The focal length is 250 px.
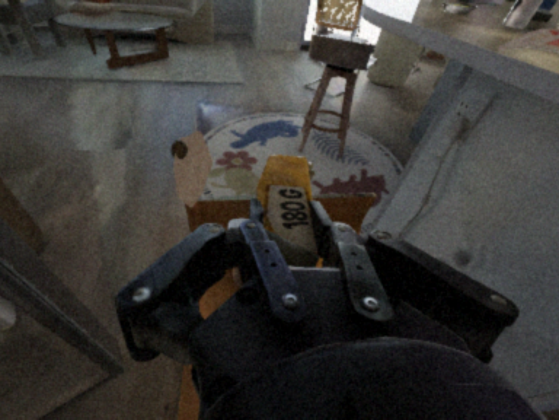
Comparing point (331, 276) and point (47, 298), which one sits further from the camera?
point (47, 298)

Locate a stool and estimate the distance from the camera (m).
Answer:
[331,51], 1.460 m

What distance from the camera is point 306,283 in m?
0.097

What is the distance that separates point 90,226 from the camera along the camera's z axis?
118.7 centimetres

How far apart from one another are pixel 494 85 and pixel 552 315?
0.462 metres

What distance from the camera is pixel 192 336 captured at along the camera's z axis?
71 millimetres

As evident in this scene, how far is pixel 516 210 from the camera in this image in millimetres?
565

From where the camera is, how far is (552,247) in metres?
0.515

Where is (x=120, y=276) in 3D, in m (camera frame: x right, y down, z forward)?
(-0.701, 0.288, 1.033)

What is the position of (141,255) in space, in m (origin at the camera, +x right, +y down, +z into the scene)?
(-0.650, 0.213, 1.119)

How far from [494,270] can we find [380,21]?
0.806m

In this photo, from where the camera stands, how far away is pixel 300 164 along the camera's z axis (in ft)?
0.661

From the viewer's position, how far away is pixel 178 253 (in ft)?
0.327

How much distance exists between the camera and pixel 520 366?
0.575 meters

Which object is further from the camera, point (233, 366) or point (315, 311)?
point (315, 311)

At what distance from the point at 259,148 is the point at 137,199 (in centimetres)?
92.8
